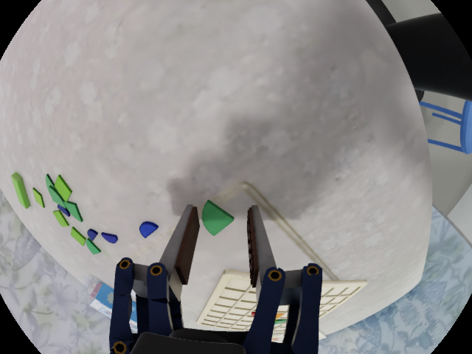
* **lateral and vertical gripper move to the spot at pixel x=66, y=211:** 20cm left, 2cm down.
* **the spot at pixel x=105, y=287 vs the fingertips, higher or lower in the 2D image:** Lower.
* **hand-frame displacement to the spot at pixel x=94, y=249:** 18cm left, 8cm down, 1cm forward.
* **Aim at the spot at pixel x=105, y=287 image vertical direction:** Down.
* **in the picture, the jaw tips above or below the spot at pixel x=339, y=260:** Above.
